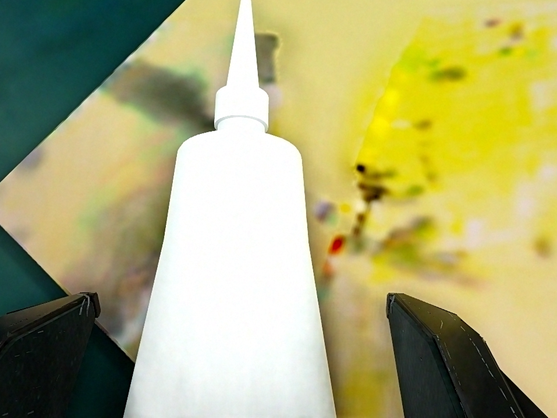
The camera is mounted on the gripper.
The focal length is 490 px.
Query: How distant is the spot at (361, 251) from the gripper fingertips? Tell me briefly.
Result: Around 32 mm to the spot at (361, 251).
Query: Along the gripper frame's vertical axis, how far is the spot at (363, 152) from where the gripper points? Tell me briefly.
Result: It's 22 mm up.
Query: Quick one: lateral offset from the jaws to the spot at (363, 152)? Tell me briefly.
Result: It's 30 mm right.
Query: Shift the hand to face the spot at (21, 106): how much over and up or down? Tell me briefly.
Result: Shift it 69 mm left and 29 mm up.
